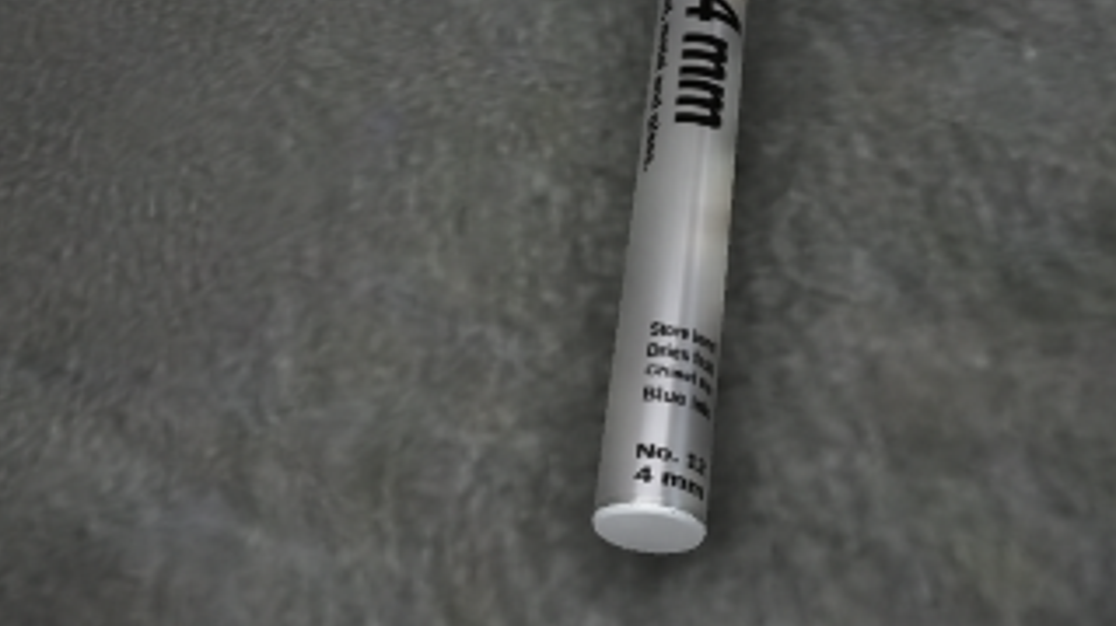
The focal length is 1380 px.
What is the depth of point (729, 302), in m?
0.19
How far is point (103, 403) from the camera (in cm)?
20.2
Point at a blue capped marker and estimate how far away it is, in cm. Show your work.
Pixel: (683, 89)
Edge pixels: (636, 189), (730, 197)
Size in pixels = √((730 - 636)² + (197 - 189)²) = 94 px
True size ≈ 1.3 cm
Distance = focal length × true size / size in pixels = 1380 × 1.3 / 94 = 19.1 cm
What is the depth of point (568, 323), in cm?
19.2
